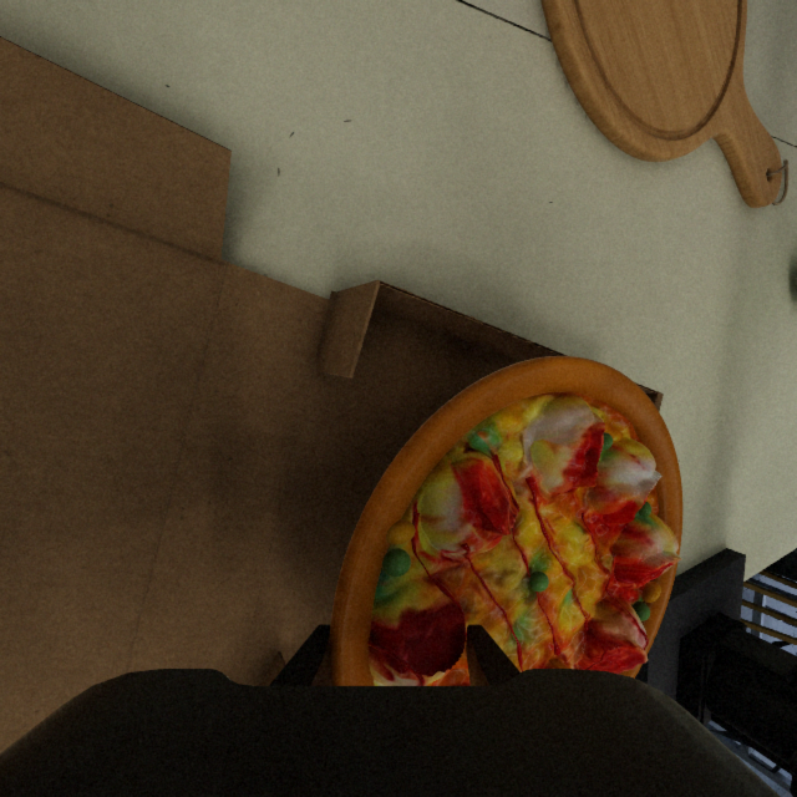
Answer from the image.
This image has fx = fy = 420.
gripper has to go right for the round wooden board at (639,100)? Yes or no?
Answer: Yes
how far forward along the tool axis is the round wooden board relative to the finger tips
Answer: It's 6.4 in.
